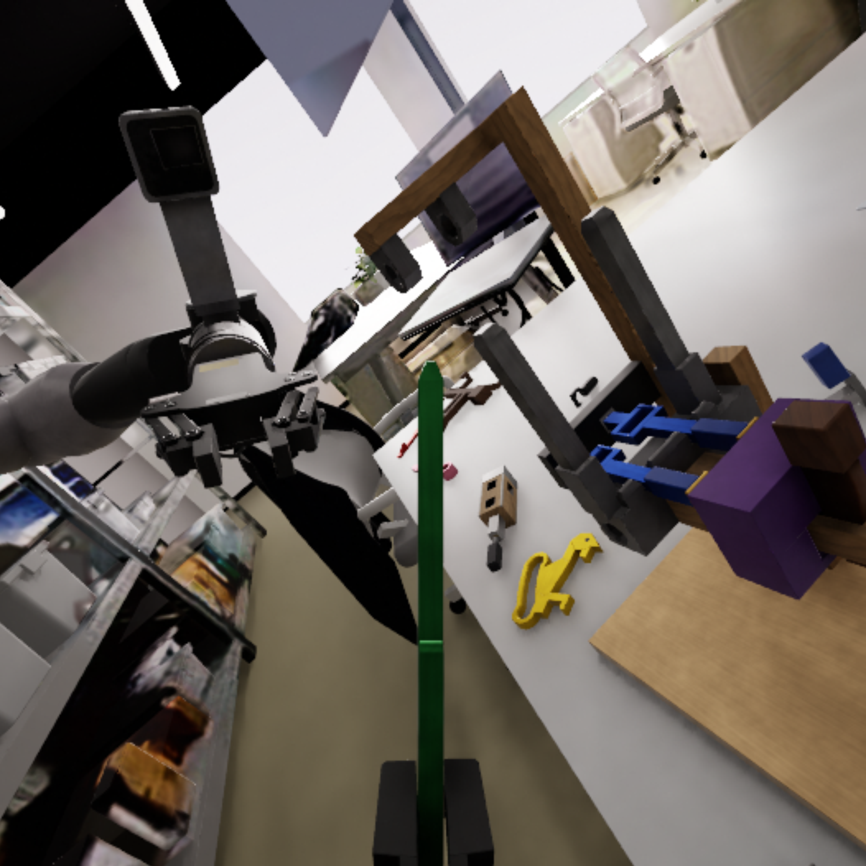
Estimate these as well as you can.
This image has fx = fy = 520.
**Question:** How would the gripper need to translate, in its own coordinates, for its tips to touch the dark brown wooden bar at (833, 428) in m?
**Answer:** The move is 0.113 m right, 0.063 m up and 0.056 m forward.

